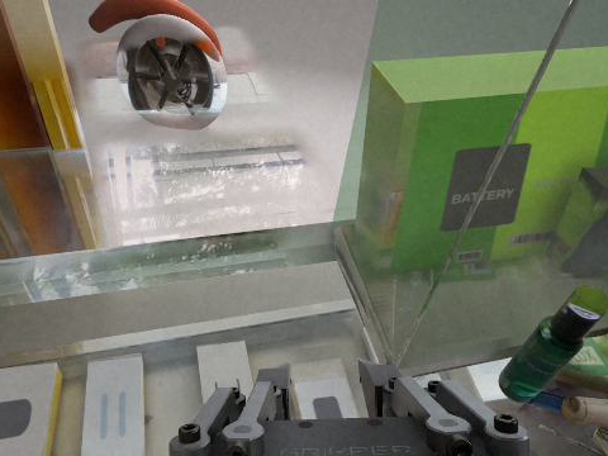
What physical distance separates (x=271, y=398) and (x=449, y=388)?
0.182 ft

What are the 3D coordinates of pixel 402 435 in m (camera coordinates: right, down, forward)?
(0.026, 0.056, 0.125)

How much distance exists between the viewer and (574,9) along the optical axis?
188 mm

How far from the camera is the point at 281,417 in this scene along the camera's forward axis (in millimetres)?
159

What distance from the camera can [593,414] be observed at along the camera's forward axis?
358 mm

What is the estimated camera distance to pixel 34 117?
1211mm

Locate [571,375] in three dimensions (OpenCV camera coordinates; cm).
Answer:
(24.1, 13.3, 42.2)

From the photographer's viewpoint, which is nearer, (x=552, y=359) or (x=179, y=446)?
(x=179, y=446)

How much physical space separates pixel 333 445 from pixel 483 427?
3.8cm

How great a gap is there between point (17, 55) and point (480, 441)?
132.6 centimetres

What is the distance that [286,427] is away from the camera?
5.15 inches

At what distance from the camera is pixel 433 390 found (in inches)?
6.11

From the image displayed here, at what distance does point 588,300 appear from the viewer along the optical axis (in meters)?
0.327

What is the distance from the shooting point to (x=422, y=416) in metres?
0.127

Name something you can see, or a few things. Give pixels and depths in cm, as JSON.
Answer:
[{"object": "green bottle", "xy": [523, 381], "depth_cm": 39.0}]

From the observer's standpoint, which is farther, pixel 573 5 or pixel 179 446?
pixel 573 5

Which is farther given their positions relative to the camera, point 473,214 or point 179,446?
point 473,214

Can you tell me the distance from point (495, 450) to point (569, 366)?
0.367 m
